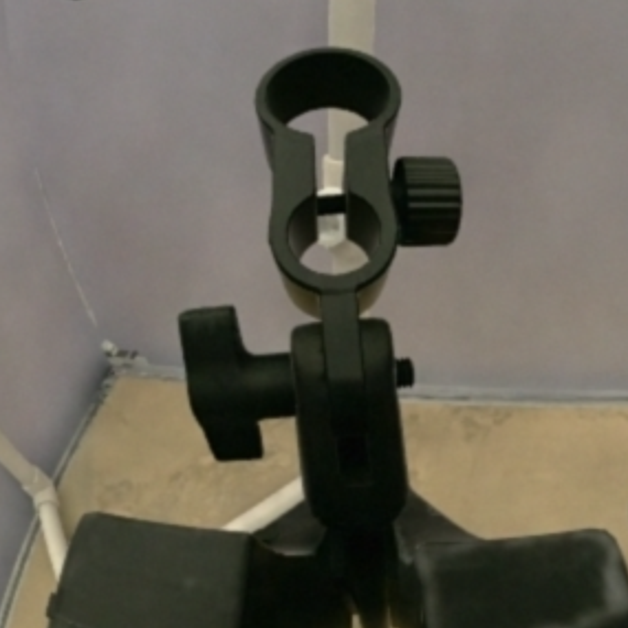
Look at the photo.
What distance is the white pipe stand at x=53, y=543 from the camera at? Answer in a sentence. The white pipe stand at x=53, y=543 sits about 34.8 centimeters away.
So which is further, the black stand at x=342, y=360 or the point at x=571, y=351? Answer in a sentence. The point at x=571, y=351 is further.
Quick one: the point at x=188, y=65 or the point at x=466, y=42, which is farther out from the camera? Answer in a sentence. The point at x=188, y=65 is further away.
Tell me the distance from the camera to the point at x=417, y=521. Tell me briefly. 7.7 centimeters or so.
